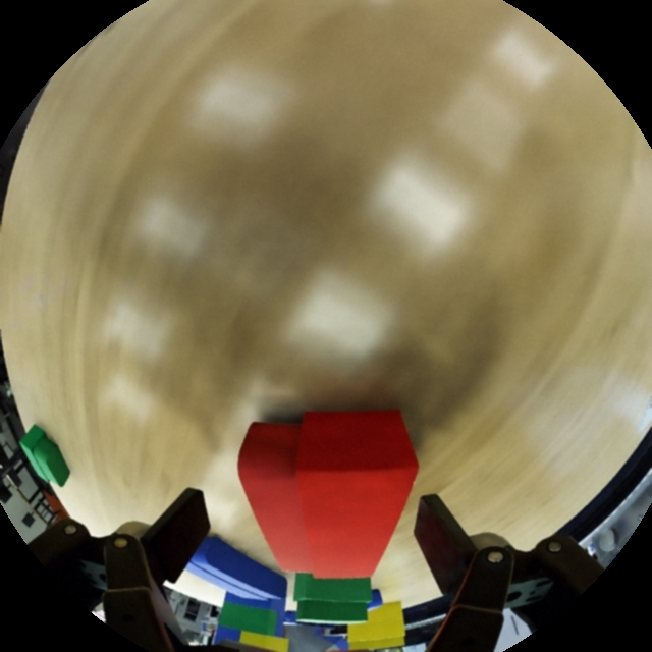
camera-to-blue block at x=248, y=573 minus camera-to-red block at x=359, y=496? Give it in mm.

70 millimeters

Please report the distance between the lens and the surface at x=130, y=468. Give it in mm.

123 millimeters

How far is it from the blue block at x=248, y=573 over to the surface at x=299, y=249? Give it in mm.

255 millimeters

